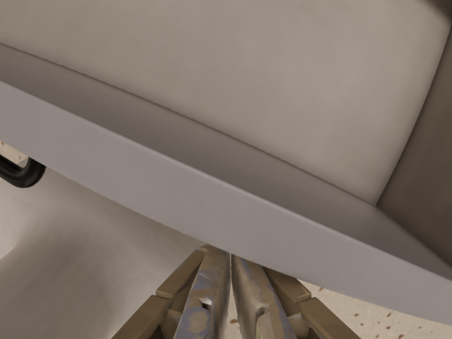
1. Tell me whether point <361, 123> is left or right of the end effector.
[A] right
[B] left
A
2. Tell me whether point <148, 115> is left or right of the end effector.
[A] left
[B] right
A
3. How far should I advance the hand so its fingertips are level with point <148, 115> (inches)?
0.9 inches
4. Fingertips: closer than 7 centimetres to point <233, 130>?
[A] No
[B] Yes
A
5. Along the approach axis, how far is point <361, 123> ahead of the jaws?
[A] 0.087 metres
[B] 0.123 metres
A
